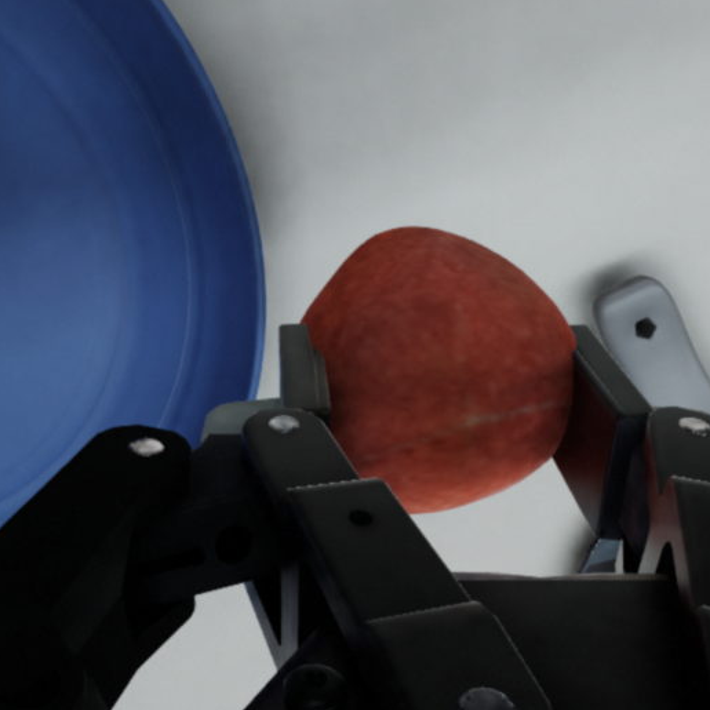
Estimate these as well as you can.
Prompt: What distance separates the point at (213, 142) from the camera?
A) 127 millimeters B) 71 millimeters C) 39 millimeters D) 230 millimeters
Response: D)

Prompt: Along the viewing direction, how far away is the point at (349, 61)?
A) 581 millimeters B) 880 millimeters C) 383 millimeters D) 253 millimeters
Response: D)

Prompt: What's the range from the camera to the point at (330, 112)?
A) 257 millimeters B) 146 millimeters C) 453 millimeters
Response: A)

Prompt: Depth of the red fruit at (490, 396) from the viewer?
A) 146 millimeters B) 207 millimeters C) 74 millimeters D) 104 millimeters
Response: A)

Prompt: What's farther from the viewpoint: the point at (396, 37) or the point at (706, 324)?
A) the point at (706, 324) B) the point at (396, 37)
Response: A)

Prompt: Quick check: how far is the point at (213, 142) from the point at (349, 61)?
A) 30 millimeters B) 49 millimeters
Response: B)

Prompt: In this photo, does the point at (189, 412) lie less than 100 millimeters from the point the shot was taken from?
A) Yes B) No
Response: B)

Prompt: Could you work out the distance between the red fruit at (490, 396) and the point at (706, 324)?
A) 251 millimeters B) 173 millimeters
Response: B)

